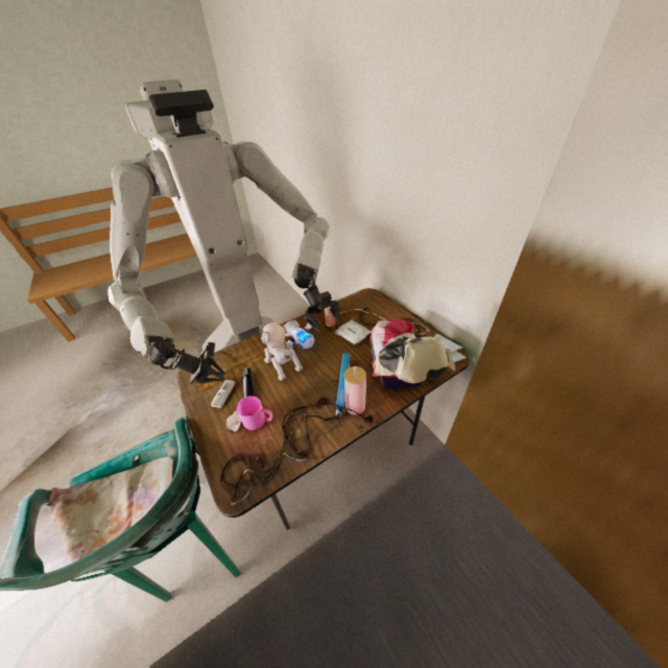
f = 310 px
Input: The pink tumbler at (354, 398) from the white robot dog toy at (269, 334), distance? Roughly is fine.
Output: 16 inches.
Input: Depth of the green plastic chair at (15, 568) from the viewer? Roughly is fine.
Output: 30 inches.
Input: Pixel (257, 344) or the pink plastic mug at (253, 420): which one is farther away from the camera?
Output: Pixel (257, 344).
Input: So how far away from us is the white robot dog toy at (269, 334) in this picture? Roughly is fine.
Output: 47 inches.
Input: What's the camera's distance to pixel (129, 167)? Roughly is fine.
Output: 40 inches.
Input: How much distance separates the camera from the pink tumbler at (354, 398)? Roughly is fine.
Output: 41 inches.
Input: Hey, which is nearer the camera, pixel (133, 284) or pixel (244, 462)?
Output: Pixel (244, 462).
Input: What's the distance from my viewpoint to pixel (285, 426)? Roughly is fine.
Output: 43 inches.
